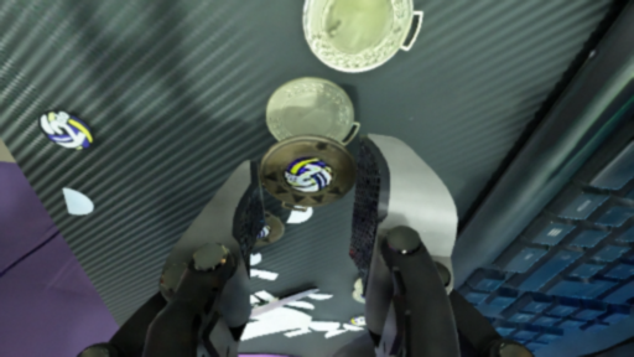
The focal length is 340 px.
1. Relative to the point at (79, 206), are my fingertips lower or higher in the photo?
higher
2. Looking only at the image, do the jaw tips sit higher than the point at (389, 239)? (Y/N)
Y
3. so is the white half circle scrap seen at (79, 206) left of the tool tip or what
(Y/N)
Y
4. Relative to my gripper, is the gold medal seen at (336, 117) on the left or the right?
right
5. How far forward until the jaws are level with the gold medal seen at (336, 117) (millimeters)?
23
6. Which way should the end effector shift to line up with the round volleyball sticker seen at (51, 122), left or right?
left
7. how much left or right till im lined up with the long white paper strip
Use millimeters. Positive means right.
-47
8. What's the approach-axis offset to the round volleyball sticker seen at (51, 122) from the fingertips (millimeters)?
23
